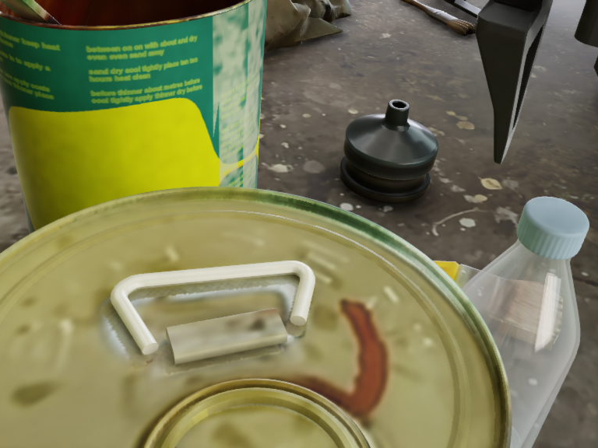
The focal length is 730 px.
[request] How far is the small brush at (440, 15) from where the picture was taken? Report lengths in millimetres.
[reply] About 985 mm.
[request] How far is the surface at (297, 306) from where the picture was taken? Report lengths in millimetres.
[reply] About 232 mm.
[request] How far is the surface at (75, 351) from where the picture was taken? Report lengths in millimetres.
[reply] About 215 mm.
